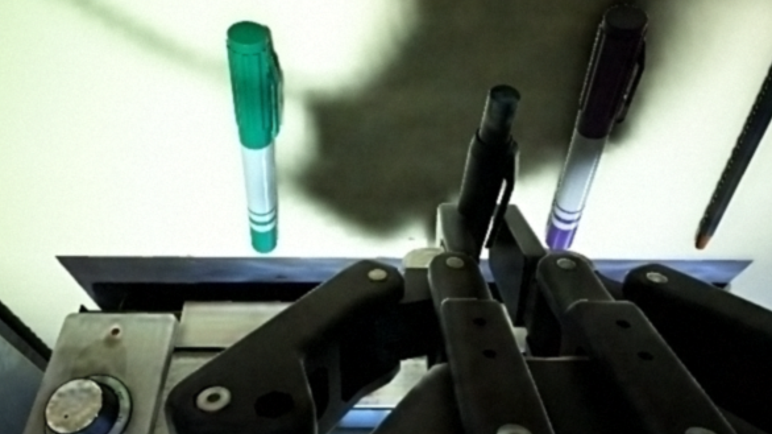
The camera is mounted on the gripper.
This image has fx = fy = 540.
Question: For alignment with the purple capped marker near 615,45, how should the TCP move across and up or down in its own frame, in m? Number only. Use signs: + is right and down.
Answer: 0.055, -0.051

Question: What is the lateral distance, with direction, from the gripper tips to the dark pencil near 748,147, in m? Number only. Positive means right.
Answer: 0.139

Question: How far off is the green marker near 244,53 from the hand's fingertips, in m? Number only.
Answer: 0.104

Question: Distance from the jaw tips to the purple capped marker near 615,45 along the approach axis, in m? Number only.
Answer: 0.048

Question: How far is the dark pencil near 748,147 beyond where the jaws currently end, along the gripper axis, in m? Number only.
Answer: 0.084

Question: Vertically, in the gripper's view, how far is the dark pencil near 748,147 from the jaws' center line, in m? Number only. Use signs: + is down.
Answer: -0.004

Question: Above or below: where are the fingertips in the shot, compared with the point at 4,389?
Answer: above

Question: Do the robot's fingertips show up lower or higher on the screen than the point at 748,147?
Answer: lower

